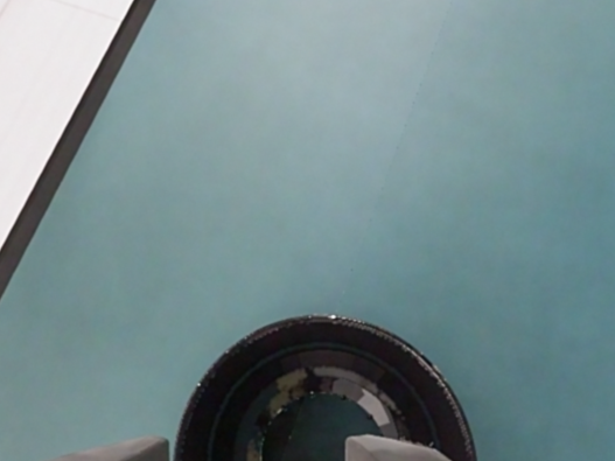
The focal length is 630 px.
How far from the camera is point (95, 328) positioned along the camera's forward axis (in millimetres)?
230

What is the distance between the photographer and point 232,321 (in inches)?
9.06

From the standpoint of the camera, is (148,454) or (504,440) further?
(504,440)

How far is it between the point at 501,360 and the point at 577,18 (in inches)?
5.64

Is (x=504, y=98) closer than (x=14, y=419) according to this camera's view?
No

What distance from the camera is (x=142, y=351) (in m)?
0.227

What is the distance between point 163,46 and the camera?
0.872ft

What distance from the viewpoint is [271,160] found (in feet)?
0.817

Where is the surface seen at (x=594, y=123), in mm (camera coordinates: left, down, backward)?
(-110, -41, -250)

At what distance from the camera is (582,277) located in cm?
23.2

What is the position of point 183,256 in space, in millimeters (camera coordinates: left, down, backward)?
(47, 10, -238)

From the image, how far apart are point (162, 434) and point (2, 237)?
0.920 m

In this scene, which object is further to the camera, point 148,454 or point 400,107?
point 400,107

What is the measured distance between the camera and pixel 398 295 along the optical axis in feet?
0.758

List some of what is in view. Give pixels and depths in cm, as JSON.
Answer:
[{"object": "black container", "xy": [265, 377], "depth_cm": 19.7}]

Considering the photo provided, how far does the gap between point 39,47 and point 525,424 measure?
3.734 feet

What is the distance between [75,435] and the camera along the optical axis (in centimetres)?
21.9

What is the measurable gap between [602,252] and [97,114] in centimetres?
20.2
